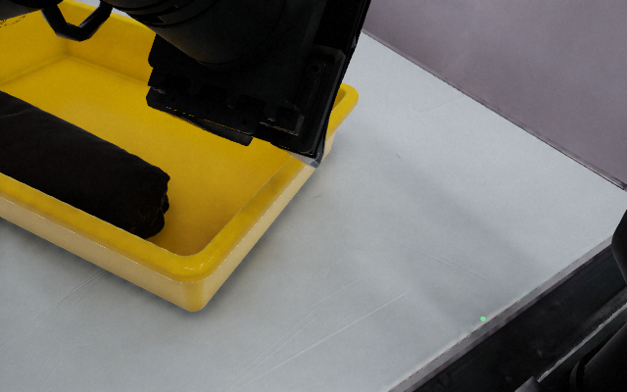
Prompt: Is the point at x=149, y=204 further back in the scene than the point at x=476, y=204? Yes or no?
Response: No

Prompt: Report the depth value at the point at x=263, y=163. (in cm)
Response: 42.7 cm

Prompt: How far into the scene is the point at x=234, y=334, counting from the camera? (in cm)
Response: 29.5 cm

